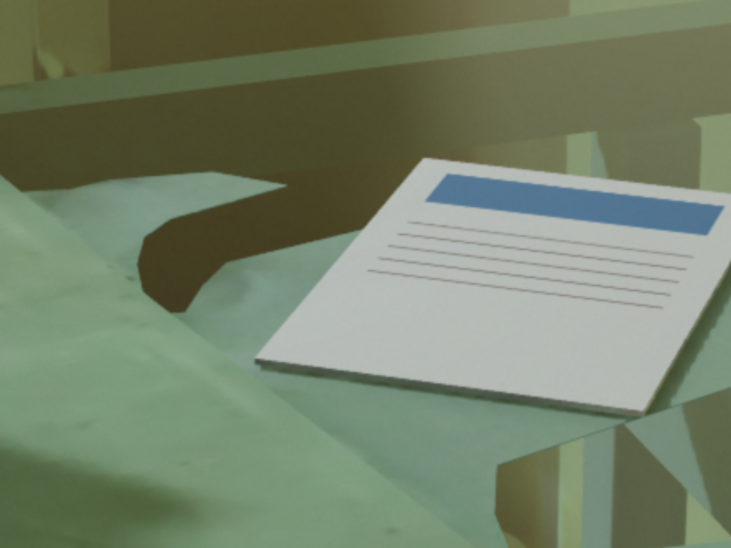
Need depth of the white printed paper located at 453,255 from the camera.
64.6 centimeters.
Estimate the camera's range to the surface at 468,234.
65.5 centimeters.
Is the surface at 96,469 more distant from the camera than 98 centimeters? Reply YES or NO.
NO.
